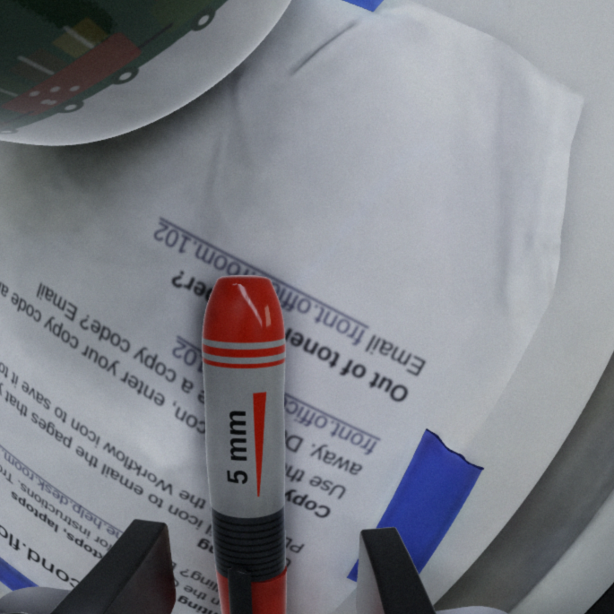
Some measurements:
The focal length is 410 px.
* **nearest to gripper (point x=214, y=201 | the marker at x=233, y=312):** the marker at x=233, y=312
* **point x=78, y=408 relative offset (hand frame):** 6.2 centimetres to the left, then 2.3 centimetres up, then 4.0 centimetres forward
